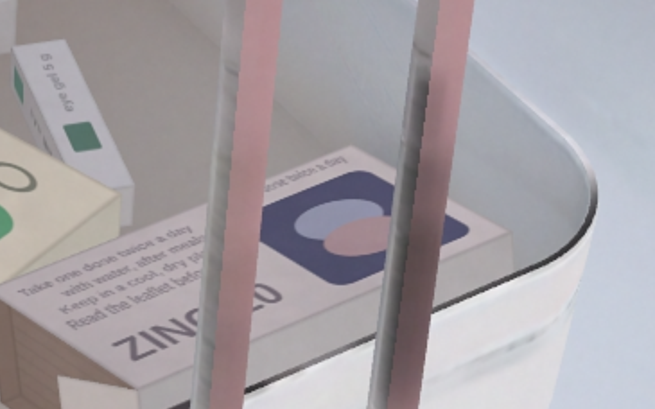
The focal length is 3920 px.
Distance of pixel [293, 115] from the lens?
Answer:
Pixel [293, 115] sits about 4.6ft away.
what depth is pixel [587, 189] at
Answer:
About 4.2ft.
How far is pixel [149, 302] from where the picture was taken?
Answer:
That's 4.1ft.
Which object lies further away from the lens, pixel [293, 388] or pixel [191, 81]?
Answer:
Pixel [191, 81].
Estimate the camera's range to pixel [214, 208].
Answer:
3.6ft or so.
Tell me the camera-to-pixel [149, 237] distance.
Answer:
Roughly 4.2ft.
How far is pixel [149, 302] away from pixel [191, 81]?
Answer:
Looks like 0.6ft.
